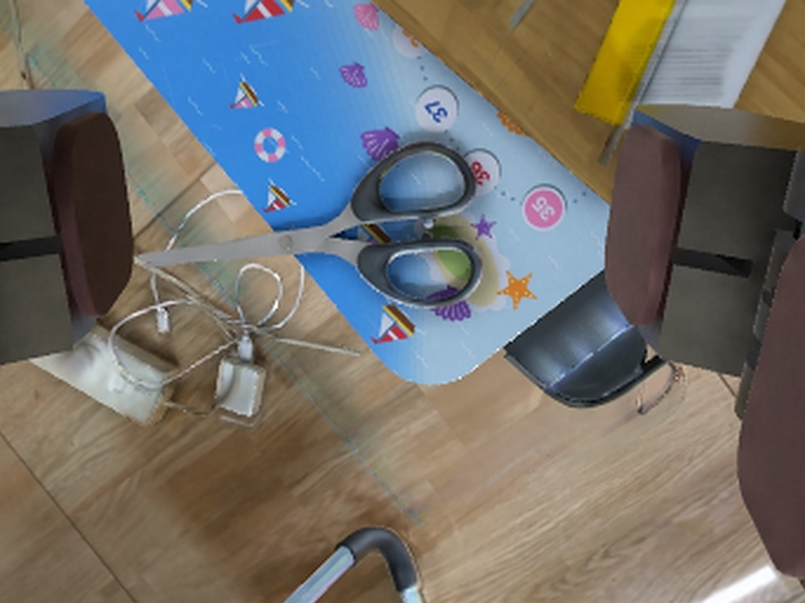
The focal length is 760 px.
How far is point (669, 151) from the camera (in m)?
0.111
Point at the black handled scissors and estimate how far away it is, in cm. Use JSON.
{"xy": [293, 241], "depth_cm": 37.5}
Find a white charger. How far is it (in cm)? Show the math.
Location: (245, 389)
Opposite edges: (237, 411), (246, 365)
Size in the image = √((246 − 237)² + (411 − 365)²) = 47 px
Physical size ≈ 4.5 cm
Depth = focal length × physical size / size in the image = 760 × 4.5 / 47 = 72.8 cm
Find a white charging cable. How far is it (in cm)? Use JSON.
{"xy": [245, 345], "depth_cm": 70.1}
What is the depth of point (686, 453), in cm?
65.2
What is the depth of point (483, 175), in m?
0.356
